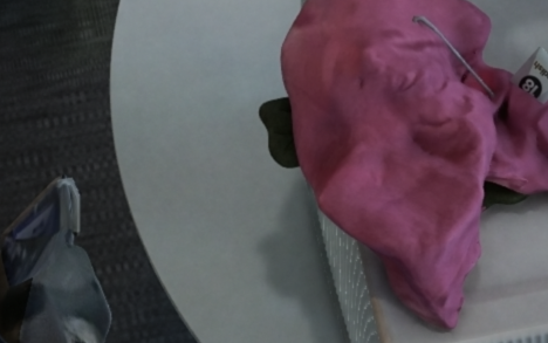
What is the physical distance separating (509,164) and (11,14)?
153.0 centimetres

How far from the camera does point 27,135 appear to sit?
2.628 m

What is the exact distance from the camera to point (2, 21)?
9.016 feet

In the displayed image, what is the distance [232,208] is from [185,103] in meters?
0.111

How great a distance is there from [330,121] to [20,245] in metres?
0.268

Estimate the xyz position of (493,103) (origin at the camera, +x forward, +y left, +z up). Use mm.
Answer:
(1372, -146, 45)

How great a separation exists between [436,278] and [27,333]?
25.4 cm

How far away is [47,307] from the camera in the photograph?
1223mm

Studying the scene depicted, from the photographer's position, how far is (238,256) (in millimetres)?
1535

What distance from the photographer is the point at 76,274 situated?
1.265m

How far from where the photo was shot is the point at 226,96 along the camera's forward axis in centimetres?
162.8

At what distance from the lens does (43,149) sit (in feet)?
8.571

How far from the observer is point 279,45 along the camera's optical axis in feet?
5.431

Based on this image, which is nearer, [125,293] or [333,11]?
[333,11]

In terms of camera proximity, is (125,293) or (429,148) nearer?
(429,148)

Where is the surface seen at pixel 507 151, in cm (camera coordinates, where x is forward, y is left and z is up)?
(133.9, -15.2, 1.3)

